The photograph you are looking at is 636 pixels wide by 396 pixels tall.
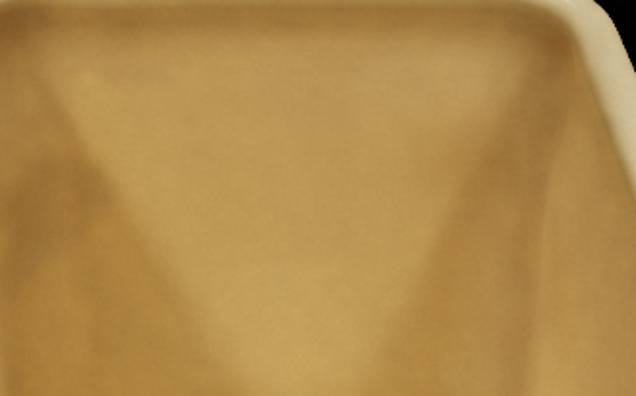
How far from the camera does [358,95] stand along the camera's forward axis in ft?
0.579

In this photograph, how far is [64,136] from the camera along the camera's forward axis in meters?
0.178

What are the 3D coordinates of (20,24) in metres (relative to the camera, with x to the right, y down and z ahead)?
(-0.036, -0.021, 0.166)

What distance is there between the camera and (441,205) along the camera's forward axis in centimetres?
18.8

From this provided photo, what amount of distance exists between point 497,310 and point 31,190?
6.7 centimetres

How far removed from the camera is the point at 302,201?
0.187 metres

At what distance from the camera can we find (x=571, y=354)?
0.168 meters

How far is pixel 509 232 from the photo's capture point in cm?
18.8

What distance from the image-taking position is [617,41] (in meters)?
0.157

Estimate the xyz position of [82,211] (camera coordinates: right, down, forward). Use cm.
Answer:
(-3.2, 0.2, 18.6)

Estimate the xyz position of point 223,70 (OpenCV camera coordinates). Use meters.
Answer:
(-0.012, -0.016, 0.173)

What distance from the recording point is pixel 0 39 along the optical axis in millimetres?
166

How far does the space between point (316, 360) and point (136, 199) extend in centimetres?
3.9

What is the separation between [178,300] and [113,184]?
22mm

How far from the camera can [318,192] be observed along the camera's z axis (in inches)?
7.32
